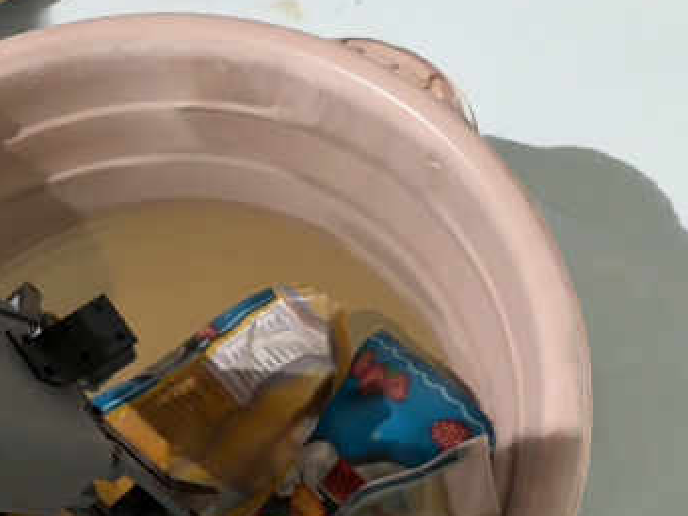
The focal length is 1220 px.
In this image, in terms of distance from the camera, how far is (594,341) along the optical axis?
730 millimetres

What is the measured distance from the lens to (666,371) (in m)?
0.719

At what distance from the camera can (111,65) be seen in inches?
25.48

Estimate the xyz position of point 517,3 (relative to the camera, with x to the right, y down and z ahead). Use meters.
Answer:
(0.119, -0.174, 0.862)

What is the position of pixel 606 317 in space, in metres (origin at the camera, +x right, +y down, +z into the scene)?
(0.157, 0.036, 0.738)

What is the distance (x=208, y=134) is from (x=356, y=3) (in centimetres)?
22.8

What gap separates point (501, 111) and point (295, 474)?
0.316m

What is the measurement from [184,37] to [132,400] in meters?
0.188

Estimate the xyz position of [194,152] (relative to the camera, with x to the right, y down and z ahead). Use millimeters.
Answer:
(-84, -59, 694)

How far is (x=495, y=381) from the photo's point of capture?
0.607 meters

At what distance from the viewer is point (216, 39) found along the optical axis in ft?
2.083

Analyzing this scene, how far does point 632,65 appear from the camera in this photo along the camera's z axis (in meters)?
0.832

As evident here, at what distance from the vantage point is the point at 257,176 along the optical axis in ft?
2.285

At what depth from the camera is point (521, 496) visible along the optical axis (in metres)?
0.530

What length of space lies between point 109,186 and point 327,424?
0.647ft

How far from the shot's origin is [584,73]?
0.830 meters
